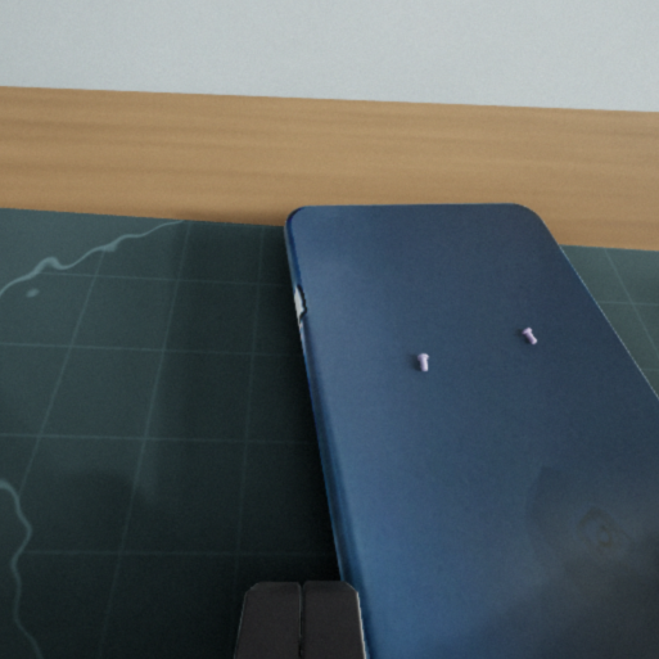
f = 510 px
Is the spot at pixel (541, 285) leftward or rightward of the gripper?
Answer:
right
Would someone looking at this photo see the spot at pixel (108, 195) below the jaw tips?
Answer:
no
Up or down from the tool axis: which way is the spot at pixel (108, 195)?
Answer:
up
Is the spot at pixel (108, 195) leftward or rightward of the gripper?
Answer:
left
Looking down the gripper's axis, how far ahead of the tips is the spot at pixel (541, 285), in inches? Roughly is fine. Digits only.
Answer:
2
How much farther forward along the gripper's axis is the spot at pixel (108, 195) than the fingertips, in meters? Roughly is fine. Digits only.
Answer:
0.11
